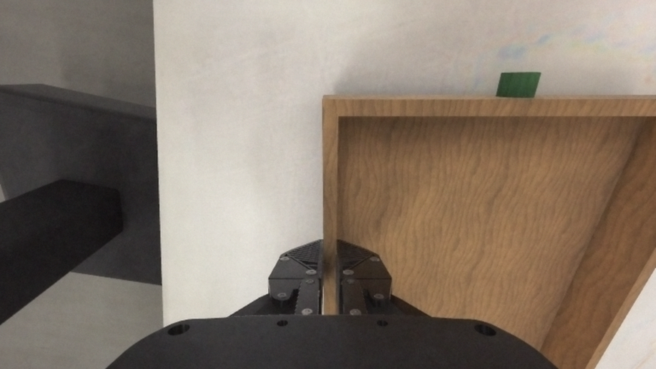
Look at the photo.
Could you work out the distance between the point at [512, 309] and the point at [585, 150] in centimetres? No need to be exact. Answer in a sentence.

The distance of the point at [512, 309] from the point at [585, 150] is about 14 cm.

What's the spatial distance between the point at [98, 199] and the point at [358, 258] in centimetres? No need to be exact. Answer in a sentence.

Going straight from the point at [98, 199] to the point at [358, 258] covers 81 cm.

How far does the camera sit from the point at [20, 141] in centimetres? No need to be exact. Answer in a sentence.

From the lens, the point at [20, 141] is about 67 cm away.

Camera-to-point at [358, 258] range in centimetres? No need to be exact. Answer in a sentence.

From the viewpoint of this photo, the point at [358, 258] is 14 cm away.

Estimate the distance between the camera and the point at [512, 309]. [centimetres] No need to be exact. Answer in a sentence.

In camera coordinates, the point at [512, 309] has a depth of 23 cm.

